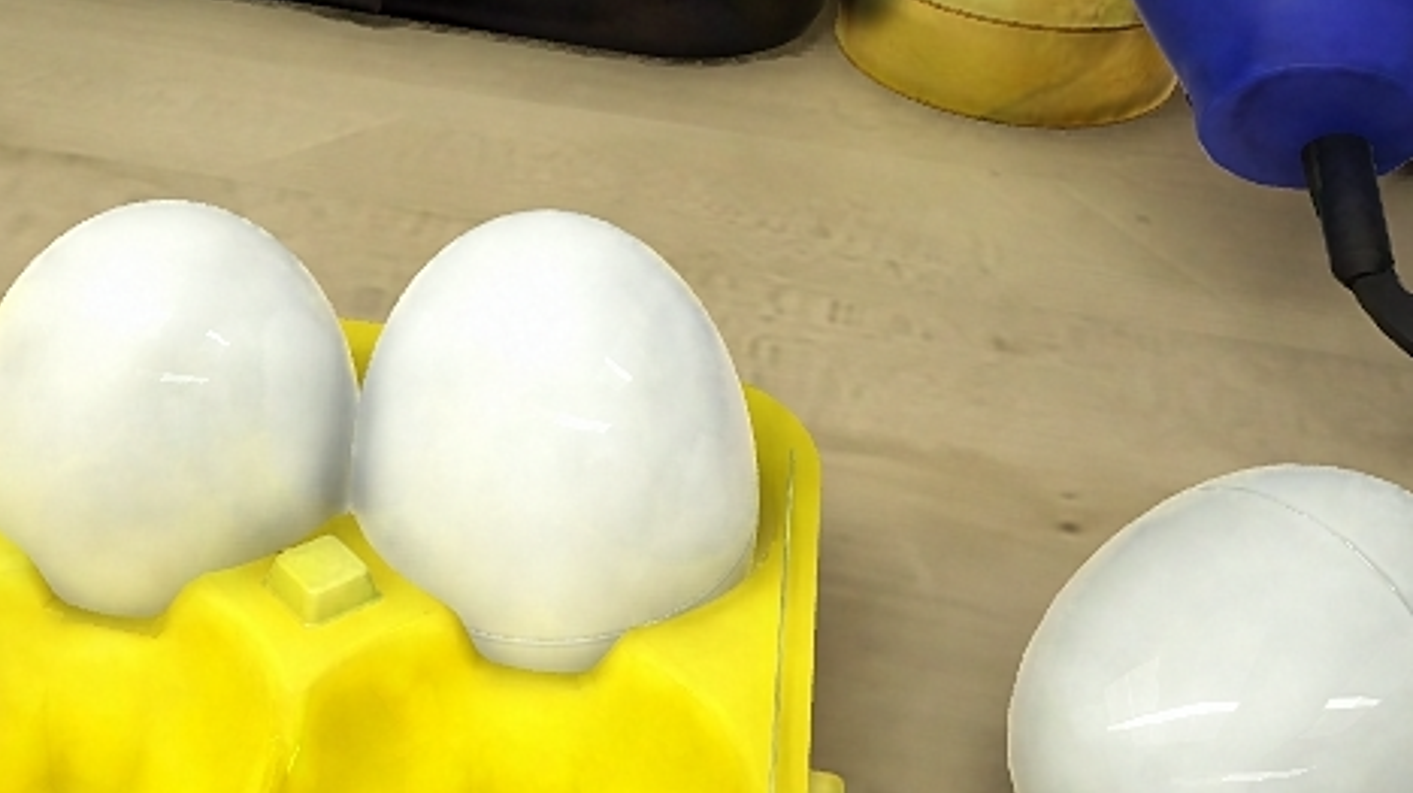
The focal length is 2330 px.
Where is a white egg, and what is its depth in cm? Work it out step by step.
Position in the image: (597, 370)
Edge pixels: (441, 251), (645, 623)
Size in pixels = √((645 − 441)² + (623 − 251)²) = 424 px
Physical size ≈ 4.4 cm
Distance from the camera = focal length × physical size ÷ size in pixels = 2330 × 4.4 ÷ 424 = 24.2 cm
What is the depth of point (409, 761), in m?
0.240
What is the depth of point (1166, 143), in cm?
42.6
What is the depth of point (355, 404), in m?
0.256
